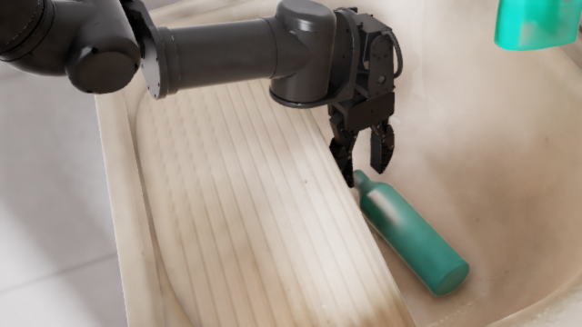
Prompt: What's the camera depth reading for the green bottle at x=410, y=246 (inches)?
Response: 35.0 inches

Prompt: Estimate the camera's range to pixel x=26, y=293. Measure in inches.
Response: 54.1 inches

Prompt: Please report how much more distance separates the camera from pixel x=65, y=110 than from pixel x=254, y=58. Measure in inches.
Response: 12.8 inches

Prompt: Which of the two, pixel x=105, y=227 or pixel x=145, y=139, is further from the camera?
Response: pixel x=105, y=227

Prompt: Looking at this photo, what's the depth of pixel x=248, y=273 (inches)?
Response: 27.8 inches

